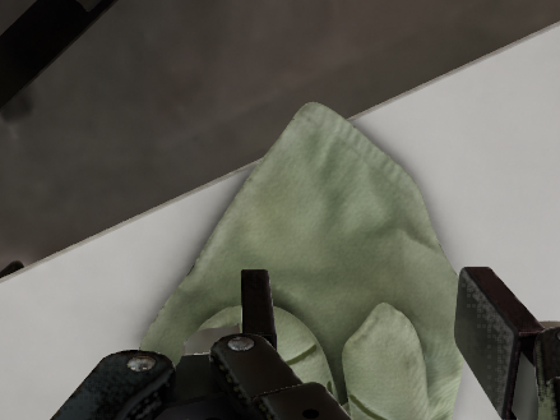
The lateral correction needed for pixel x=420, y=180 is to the right.
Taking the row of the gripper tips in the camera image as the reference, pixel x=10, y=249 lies above it.
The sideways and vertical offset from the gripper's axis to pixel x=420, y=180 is 89 mm right and 47 mm down.
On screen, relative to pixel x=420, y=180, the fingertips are lower.
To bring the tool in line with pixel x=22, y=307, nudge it left.
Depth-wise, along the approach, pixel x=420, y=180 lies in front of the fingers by 279 mm.
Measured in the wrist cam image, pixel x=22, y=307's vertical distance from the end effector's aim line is 118 mm down.
